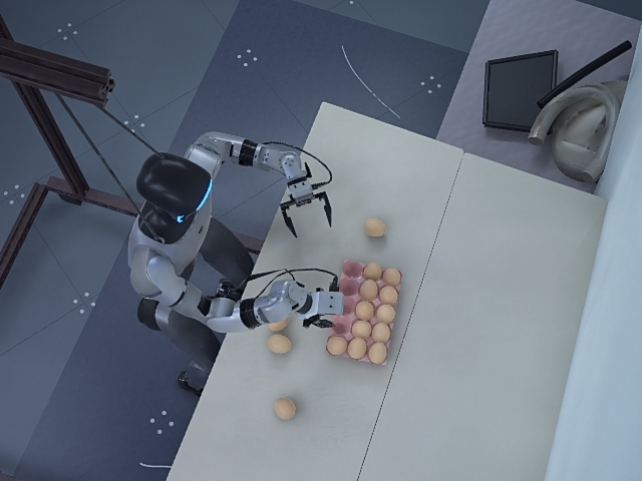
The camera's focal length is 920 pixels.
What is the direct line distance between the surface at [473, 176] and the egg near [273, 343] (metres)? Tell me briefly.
About 0.67m.
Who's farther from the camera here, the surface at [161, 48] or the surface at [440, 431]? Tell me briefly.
The surface at [161, 48], I'd say.
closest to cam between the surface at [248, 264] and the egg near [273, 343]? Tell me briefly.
The egg near [273, 343], I think.
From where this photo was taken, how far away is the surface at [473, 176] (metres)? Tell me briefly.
Estimated at 2.35m.
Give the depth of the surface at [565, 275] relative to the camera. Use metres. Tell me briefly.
Somewhere near 2.25m.
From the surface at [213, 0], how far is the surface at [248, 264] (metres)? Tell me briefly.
~1.37m
